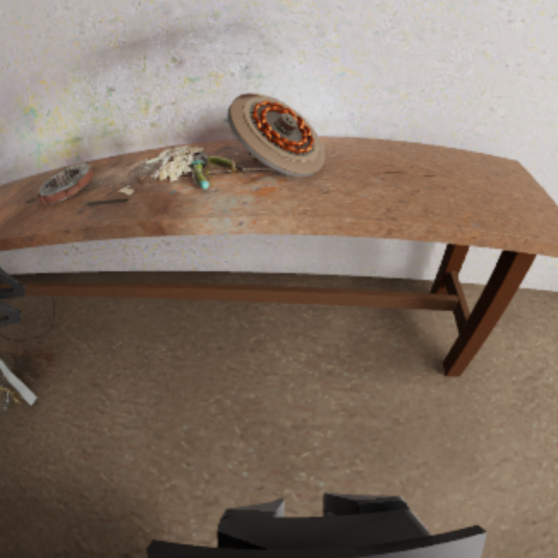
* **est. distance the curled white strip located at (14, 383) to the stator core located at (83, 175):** 777 mm
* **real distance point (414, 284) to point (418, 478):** 653 mm
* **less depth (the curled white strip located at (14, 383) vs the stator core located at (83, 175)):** The stator core
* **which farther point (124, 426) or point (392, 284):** Point (392, 284)
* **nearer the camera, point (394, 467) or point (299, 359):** Point (394, 467)
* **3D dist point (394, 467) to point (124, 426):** 712 mm
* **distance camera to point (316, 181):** 585 mm
